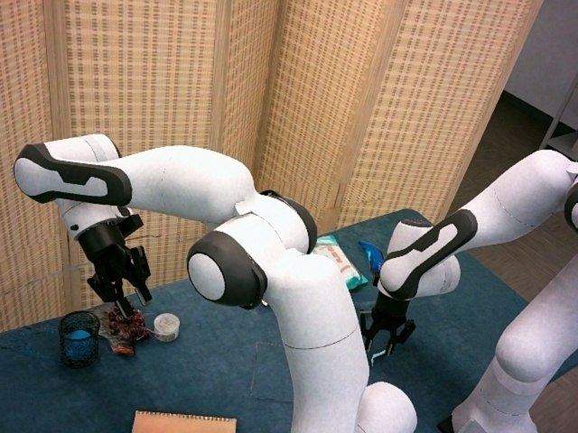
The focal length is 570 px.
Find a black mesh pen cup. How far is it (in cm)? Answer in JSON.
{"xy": [70, 362], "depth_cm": 127.5}
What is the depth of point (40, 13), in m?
1.520
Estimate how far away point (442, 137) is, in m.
2.211
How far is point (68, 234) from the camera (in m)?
2.020
